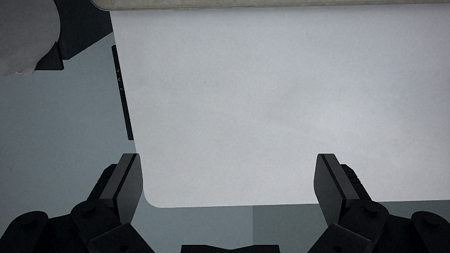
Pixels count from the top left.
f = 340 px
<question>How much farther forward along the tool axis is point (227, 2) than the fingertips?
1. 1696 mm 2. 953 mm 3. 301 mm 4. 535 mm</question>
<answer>3</answer>
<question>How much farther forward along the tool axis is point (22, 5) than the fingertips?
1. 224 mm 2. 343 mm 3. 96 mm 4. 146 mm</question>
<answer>2</answer>
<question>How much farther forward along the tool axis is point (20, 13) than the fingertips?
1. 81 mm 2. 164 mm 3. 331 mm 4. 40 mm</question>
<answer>3</answer>
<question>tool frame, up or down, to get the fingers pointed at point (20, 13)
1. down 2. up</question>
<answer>2</answer>
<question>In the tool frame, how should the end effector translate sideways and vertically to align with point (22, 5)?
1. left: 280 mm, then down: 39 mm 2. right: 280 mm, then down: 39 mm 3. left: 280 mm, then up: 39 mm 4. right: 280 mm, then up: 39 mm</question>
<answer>3</answer>
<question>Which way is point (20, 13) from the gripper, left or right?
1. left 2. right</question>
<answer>1</answer>
